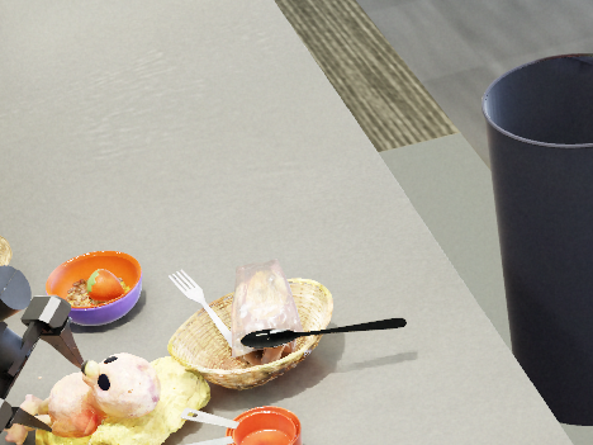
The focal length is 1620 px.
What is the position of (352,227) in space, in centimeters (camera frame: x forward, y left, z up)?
(238.3, -8.3, -0.8)

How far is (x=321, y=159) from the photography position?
2557 mm

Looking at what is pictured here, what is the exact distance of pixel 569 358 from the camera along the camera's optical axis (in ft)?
10.538

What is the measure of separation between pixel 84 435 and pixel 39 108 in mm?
960

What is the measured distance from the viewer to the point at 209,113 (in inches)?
107.38

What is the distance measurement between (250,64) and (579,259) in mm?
738

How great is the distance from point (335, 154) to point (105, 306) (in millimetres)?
523

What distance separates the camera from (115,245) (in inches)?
95.56

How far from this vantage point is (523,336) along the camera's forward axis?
3.265m

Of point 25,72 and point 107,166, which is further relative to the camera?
point 25,72

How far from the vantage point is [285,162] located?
2561 millimetres

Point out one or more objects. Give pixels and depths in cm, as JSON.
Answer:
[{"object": "spoon", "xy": [262, 335], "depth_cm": 207.1}, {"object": "pink plush toy", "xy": [115, 383], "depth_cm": 193.1}, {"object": "wicker basket", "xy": [202, 341], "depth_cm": 214.4}]

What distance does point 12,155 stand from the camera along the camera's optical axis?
2.697m

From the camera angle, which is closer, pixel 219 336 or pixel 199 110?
pixel 219 336

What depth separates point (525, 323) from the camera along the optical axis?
3.237m

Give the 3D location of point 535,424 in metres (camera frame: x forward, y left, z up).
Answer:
(1.969, -0.293, -0.247)

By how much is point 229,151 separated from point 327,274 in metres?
0.402

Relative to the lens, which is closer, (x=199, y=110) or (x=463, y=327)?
(x=463, y=327)
